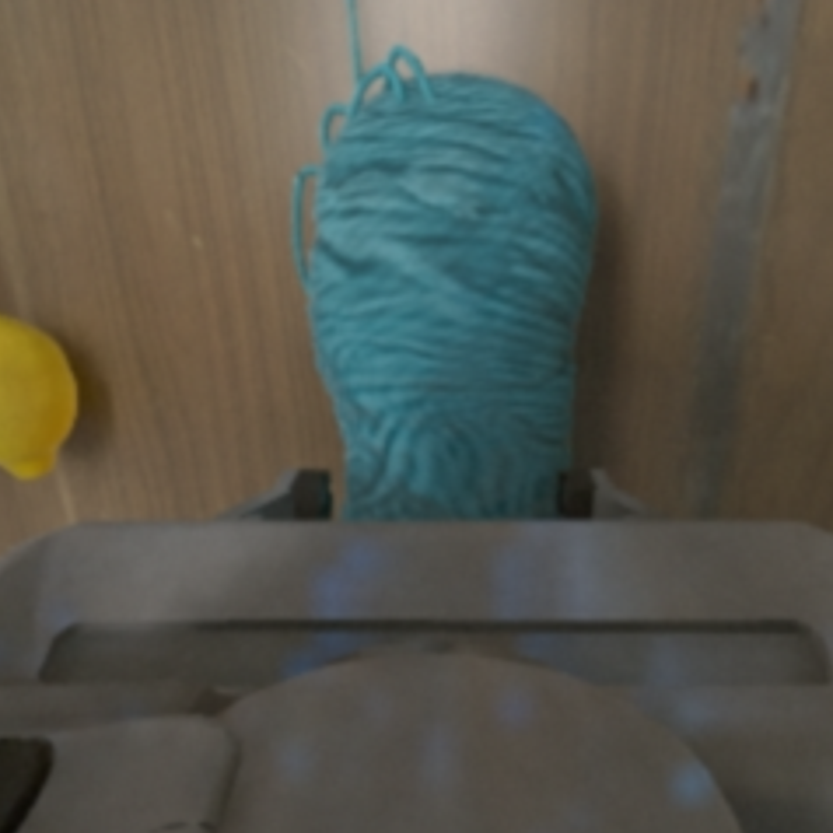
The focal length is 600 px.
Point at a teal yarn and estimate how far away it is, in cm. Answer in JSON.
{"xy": [460, 288], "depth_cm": 16.4}
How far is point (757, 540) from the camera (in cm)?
14.1
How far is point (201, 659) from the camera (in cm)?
11.0
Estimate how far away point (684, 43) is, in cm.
22.2
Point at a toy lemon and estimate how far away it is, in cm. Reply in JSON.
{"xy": [29, 411], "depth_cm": 29.2}
